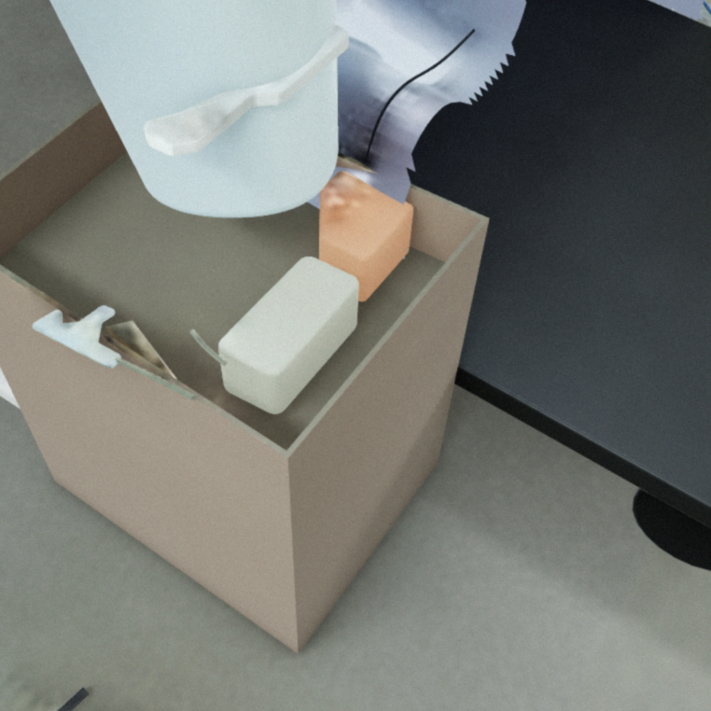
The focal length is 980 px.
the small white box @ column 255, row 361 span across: 64 millimetres
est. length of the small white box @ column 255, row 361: 111 millimetres
